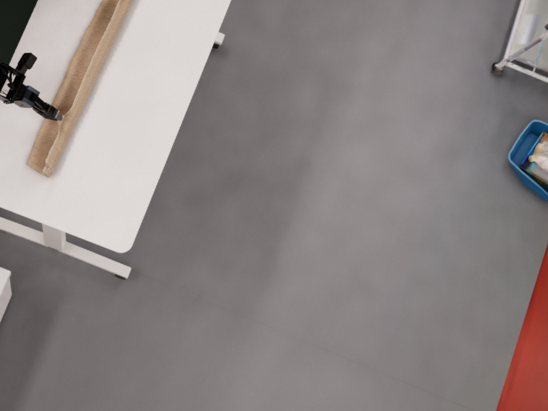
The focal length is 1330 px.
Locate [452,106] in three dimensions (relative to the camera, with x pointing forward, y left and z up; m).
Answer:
(5.473, -0.733, 0.405)

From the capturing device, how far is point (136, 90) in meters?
4.452

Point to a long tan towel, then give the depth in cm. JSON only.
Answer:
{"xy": [76, 74], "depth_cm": 442.3}

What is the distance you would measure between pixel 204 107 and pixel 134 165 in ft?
3.187

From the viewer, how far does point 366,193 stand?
17.472 feet

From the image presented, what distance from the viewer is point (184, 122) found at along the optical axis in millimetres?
5282

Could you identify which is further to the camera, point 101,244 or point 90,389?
point 90,389

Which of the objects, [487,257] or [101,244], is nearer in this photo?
[101,244]

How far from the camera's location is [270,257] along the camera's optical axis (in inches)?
204.85

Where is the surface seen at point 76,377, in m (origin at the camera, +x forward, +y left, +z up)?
(4.978, 0.737, -0.644)

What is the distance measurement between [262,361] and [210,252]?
18.39 inches

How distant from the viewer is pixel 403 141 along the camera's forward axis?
5404mm

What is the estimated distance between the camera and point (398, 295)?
524.4 cm

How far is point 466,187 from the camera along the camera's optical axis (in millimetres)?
5397

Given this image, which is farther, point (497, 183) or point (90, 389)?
point (497, 183)

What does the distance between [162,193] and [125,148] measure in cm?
81.4

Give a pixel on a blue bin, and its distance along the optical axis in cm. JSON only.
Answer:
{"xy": [517, 143], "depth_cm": 540.3}

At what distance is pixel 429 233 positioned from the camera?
5.326m

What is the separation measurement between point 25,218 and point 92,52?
91.9 centimetres
